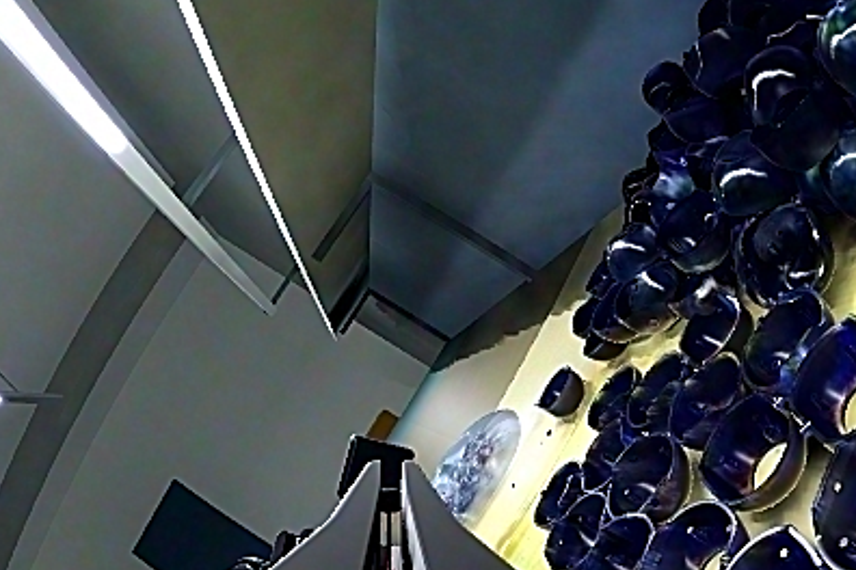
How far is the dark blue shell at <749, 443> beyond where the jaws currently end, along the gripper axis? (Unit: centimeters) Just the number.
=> 9.4
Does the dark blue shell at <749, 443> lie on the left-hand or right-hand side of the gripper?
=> right
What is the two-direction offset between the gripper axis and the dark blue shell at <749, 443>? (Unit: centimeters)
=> right: 20.7, then down: 7.5
